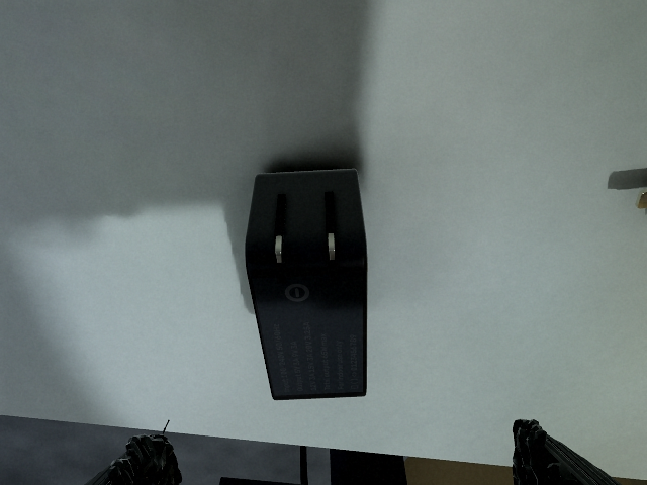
If I'm looking through this camera, how far away is the black charger at (307, 308)?
13.2 centimeters
Depth reading at the spot at (529, 40)?
13.0 centimeters
Depth reading at the spot at (431, 249)?
17.4 centimeters
